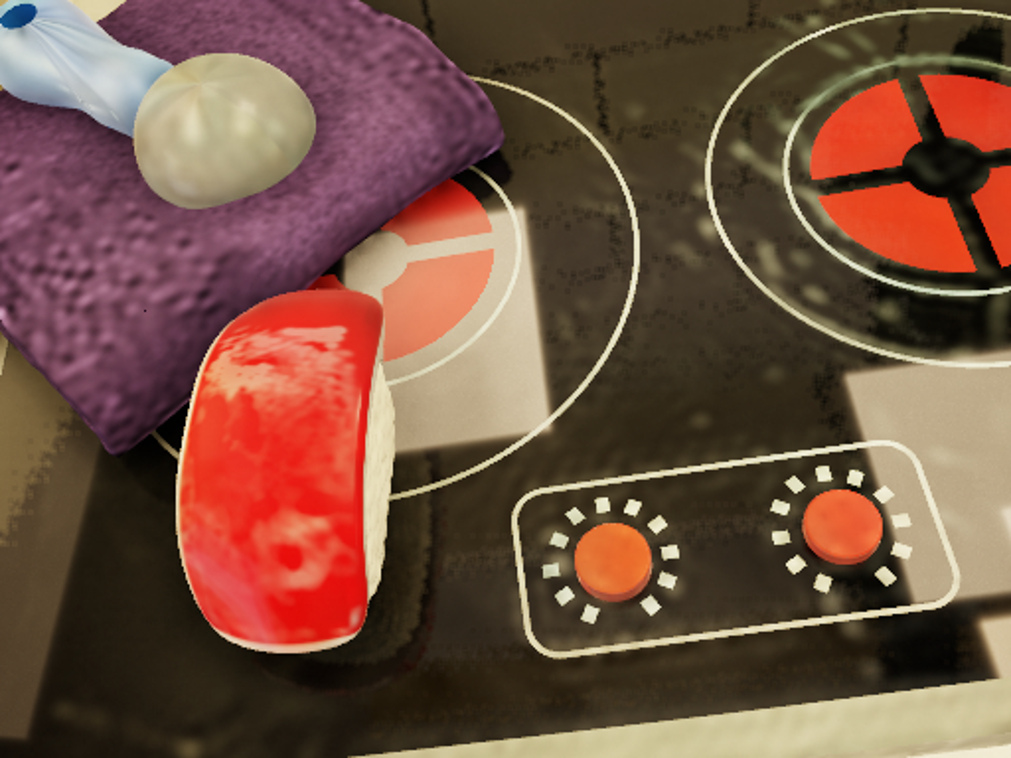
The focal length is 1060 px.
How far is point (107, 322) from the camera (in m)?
0.194
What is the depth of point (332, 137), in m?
0.215
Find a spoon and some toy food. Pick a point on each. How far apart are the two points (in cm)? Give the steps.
Spoon: at (228, 152), depth ≈ 20.5 cm
Toy food: at (289, 376), depth ≈ 16.3 cm
Difference in the image plane ≈ 4.8 cm
Depth difference = 20.5 - 16.3 = 4.2 cm
Total distance = √(difference in the image plane² + depth difference²) = √(4.8² + 4.2²) = 6.4 cm
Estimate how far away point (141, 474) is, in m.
0.196
